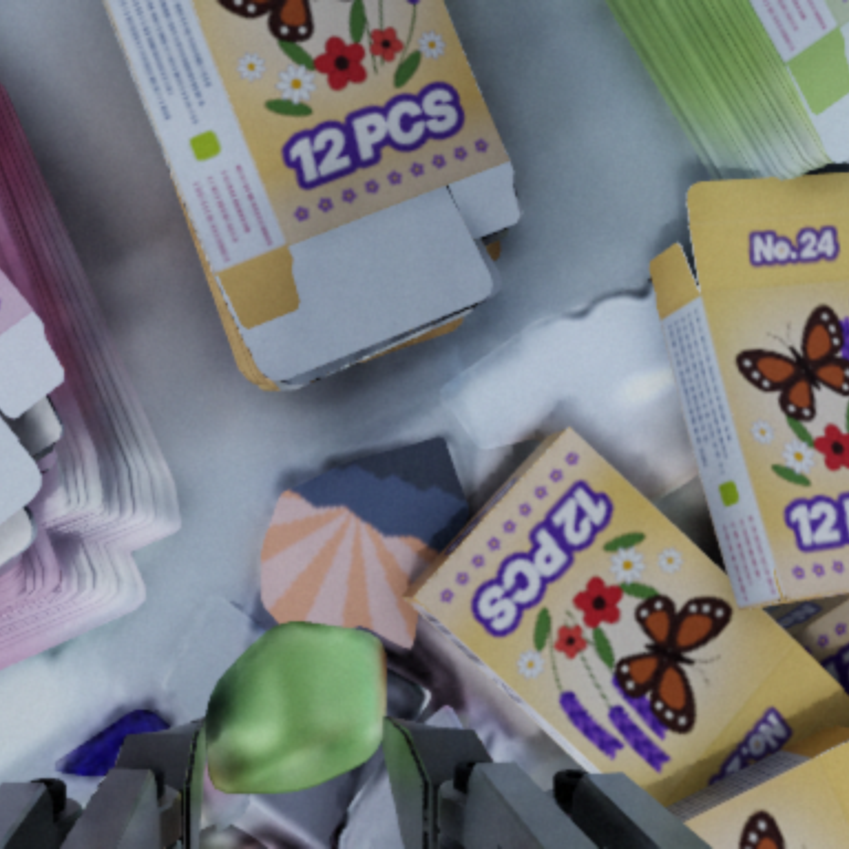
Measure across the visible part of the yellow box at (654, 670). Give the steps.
Real span ~ 10.3 cm
Opposite edges: (482, 508), (753, 763)
Span in pixels = sqrt((753 - 482)**2 + (763 - 508)**2) = 372 px
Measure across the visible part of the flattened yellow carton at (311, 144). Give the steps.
Real span ~ 8.5 cm
Opposite edges: (181, 196), (475, 79)
Span in pixels = sqrt((475 - 181)**2 + (196 - 79)**2) = 316 px
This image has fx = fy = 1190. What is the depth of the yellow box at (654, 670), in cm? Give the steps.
Distance = focal length * real span / span in pixels = 1190 * 10.3 / 372 = 32.9 cm
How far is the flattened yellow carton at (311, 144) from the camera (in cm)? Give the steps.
Distance = focal length * real span / span in pixels = 1190 * 8.5 / 316 = 32.0 cm
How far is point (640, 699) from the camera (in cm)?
32.9
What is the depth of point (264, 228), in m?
0.30
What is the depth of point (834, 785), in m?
0.32
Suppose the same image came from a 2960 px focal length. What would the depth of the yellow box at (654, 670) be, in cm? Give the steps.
Distance = focal length * real span / span in pixels = 2960 * 10.3 / 372 = 82.0 cm
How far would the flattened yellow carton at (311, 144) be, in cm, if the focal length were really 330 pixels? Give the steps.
Distance = focal length * real span / span in pixels = 330 * 8.5 / 316 = 8.9 cm
